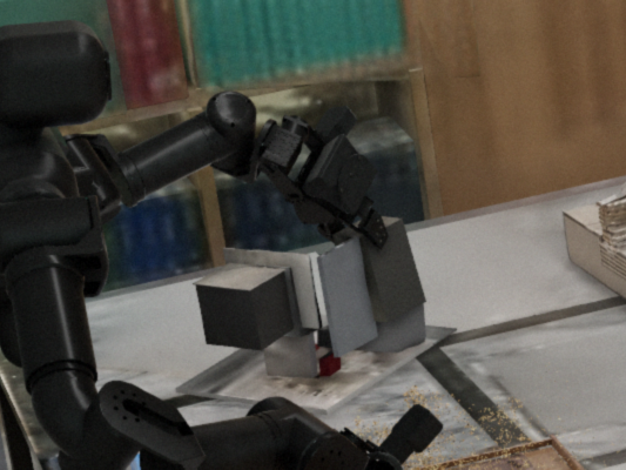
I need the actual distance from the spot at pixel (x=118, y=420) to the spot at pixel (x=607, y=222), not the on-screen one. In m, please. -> Around 1.47 metres
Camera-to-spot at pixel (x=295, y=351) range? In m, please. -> Around 4.32 metres
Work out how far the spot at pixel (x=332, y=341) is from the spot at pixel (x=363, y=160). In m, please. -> Around 0.28 metres
